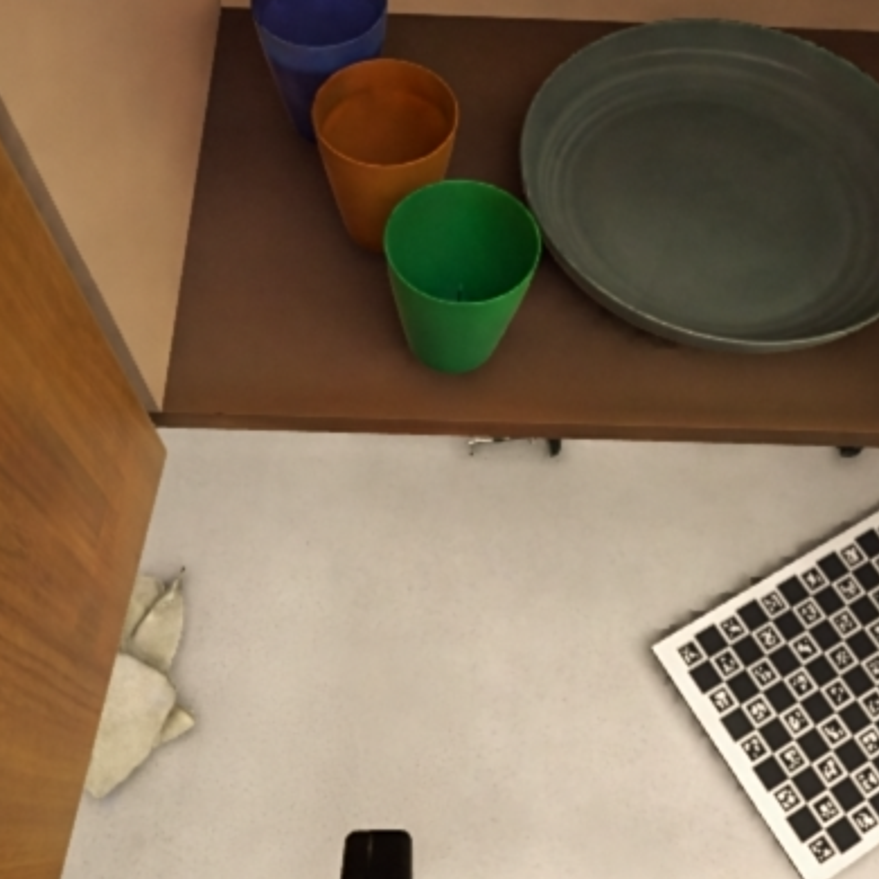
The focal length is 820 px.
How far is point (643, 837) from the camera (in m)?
0.87
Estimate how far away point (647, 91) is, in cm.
53.8
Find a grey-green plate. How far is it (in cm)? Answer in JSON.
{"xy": [812, 203], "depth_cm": 50.9}
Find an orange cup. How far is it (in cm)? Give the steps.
Pixel: (382, 147)
Edge pixels: (327, 171), (454, 129)
Apparent size = √((454 − 327)² + (171 − 129)²) = 134 px
Real size ≈ 7.5 cm
Distance from the camera = focal length × real size / apparent size = 820 × 7.5 / 134 = 45.9 cm
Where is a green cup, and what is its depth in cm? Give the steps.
Pixel: (445, 258)
Edge pixels: (410, 349), (492, 185)
Apparent size = √((492 − 410)² + (349 − 185)²) = 183 px
Real size ≈ 9.2 cm
Distance from the camera = focal length × real size / apparent size = 820 × 9.2 / 183 = 41.2 cm
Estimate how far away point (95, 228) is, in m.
0.35
